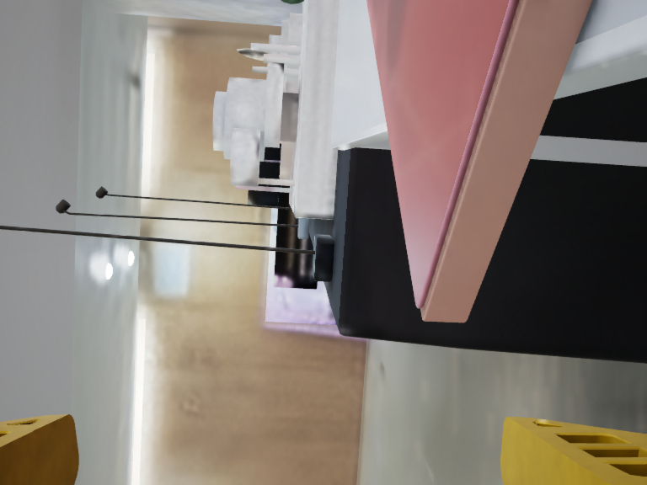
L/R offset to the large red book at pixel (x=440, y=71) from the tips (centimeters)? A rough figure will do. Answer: About 3cm to the right.
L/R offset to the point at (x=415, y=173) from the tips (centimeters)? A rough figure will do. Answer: About 3cm to the right.
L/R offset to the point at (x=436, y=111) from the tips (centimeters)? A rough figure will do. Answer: About 3cm to the right.
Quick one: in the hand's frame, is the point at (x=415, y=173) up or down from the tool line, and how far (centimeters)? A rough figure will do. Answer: Move the gripper 6cm up.
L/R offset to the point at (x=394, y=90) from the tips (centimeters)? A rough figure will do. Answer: About 3cm to the right.
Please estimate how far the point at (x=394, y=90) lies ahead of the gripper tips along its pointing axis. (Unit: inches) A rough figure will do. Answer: 3in ahead.
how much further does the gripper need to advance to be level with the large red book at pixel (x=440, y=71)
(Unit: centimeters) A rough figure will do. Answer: About 2cm.
